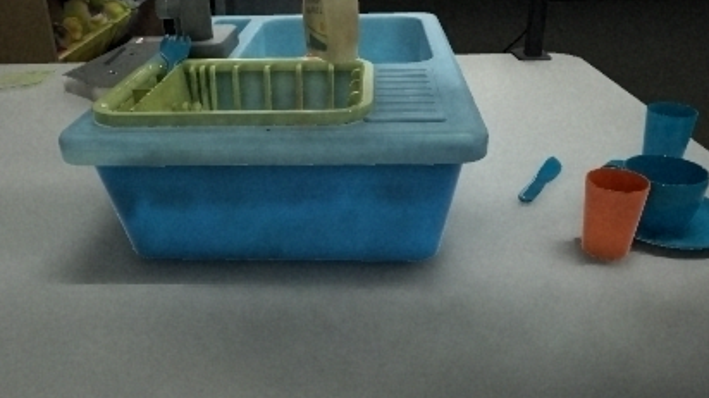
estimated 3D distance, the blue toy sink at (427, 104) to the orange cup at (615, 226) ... 149 mm
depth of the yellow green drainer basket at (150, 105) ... 441 mm
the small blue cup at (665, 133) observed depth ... 562 mm
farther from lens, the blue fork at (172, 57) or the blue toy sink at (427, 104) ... the blue fork
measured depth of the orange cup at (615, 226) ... 437 mm
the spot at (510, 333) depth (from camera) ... 381 mm
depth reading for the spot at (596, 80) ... 843 mm
